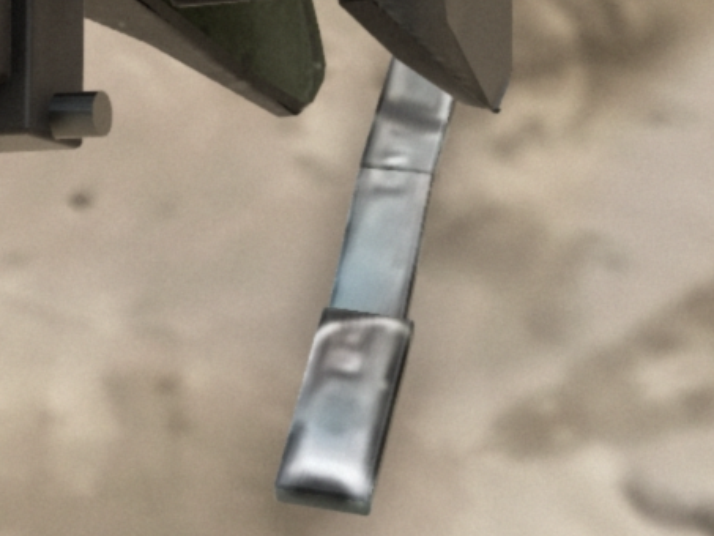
Query: Give the depth of point (431, 8) relative to the camera.
A) 36.5 centimeters
B) 72.1 centimeters
Result: A)
Query: quick check: point (2, 142) or point (303, 0) closer to cam?
A) point (2, 142)
B) point (303, 0)
Result: A)
Query: What is the depth value of point (327, 322)?
A) 41.4 centimeters
B) 23.5 centimeters
C) 7.6 centimeters
D) 13.4 centimeters
Result: A)
Query: What is the Euclidean distance between point (2, 142) and point (327, 322)?
A) 15.6 centimeters
B) 7.5 centimeters
Result: A)
Query: Point (380, 322) and point (345, 248): distance in centimetres?
Result: 2.1 centimeters
